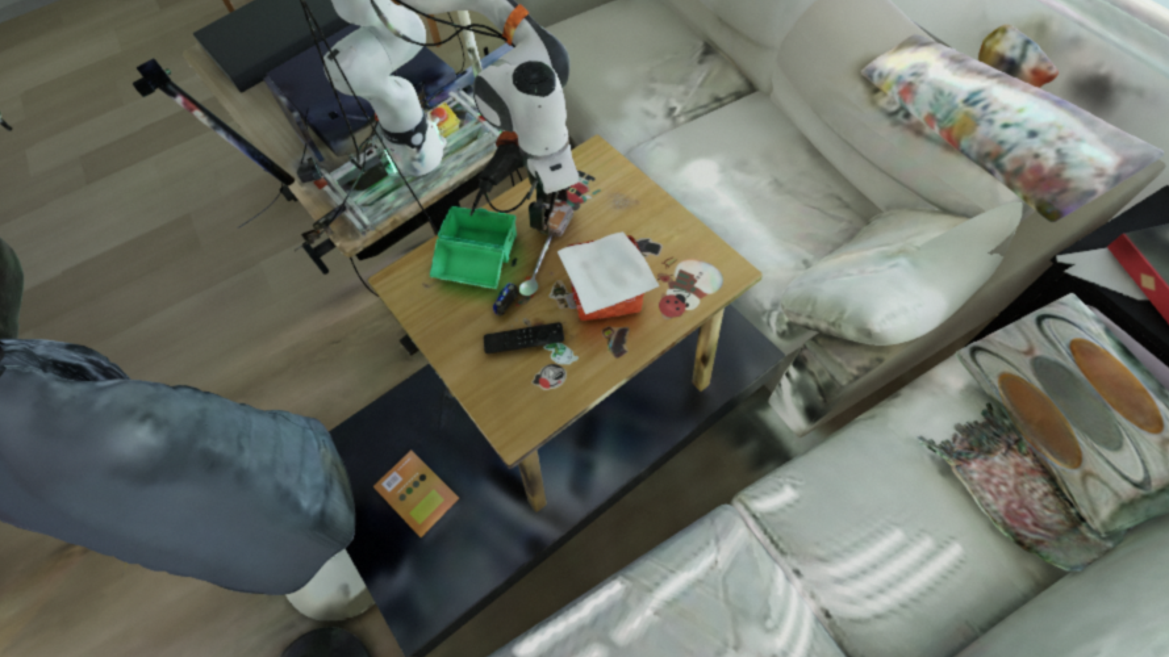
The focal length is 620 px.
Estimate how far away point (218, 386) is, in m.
2.260
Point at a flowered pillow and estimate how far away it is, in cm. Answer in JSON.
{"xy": [942, 86], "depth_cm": 170.5}
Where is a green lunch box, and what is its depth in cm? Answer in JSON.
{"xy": [485, 254], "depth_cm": 123.5}
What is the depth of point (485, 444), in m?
1.641
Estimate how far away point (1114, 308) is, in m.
1.544
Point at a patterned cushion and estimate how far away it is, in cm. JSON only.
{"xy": [1136, 456], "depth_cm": 129.7}
